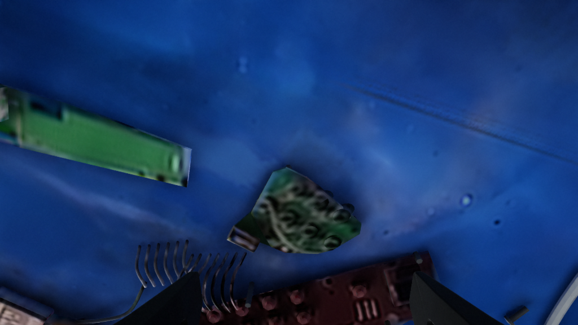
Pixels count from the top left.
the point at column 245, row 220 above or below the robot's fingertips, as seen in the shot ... above
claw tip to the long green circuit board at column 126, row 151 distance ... 84 millimetres
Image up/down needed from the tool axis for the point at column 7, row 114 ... up
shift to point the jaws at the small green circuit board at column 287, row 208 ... 7 millimetres to the left; 9 millimetres up
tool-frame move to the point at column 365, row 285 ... 30 millimetres to the right; 34 millimetres down; 37 millimetres forward
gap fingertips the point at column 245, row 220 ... 42 millimetres
